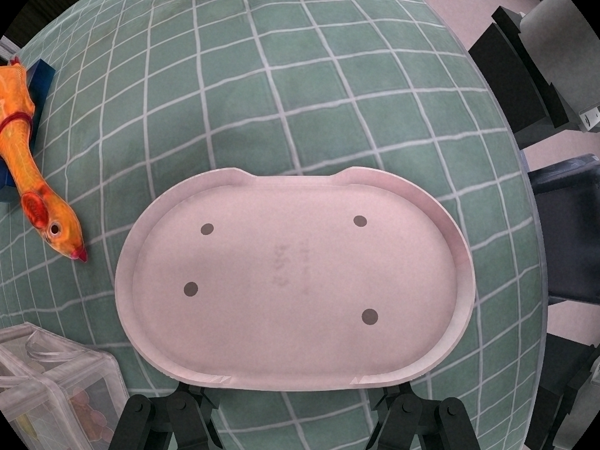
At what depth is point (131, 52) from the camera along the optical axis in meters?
0.145

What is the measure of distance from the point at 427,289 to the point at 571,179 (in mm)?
354

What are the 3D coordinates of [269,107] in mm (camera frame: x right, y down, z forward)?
(-19, -74, 140)

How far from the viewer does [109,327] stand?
0.127 m

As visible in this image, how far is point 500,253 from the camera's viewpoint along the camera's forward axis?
0.135 metres

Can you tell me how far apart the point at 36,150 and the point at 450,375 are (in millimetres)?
433

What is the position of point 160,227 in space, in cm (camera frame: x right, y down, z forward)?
(-7.5, 0.1, 11.5)

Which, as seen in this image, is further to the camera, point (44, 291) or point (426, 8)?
point (426, 8)

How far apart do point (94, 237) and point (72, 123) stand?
120 millimetres

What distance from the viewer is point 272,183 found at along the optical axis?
5.11 inches

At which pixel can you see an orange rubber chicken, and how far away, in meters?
(53,208), 0.103 meters

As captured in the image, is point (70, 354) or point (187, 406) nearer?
point (187, 406)

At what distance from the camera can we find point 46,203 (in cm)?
9.9

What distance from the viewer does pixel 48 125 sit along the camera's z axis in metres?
0.140

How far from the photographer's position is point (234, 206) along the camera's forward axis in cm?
12.3

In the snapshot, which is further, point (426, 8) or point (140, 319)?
point (426, 8)

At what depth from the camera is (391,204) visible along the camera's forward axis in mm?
124

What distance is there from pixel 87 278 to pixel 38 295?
0.096m
